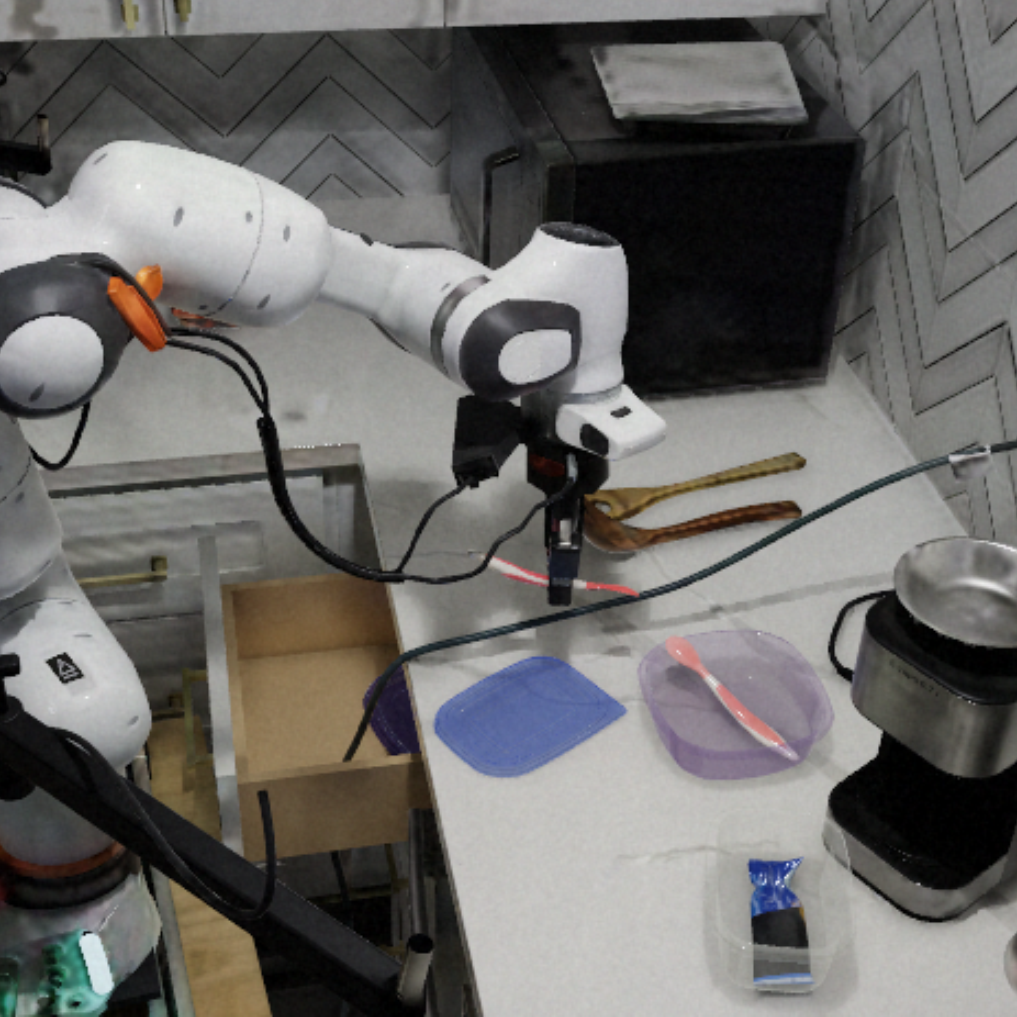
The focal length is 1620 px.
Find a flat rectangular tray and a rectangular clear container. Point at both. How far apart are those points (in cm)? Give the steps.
Flat rectangular tray: pixel (714, 73), depth ≈ 189.4 cm
Rectangular clear container: pixel (816, 870), depth ≈ 135.1 cm
Gap across the image ≈ 80.4 cm
Depth gap = 189.4 − 135.1 = 54.3 cm
Total distance = √(gap across the image² + depth gap²) = √(80.4² + 54.3²) = 97.0 cm
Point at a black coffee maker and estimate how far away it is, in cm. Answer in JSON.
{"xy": [919, 844], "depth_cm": 134.7}
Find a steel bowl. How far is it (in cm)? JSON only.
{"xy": [960, 594], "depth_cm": 128.8}
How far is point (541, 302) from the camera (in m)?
1.30
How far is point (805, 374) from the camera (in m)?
2.00
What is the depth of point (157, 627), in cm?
198.4
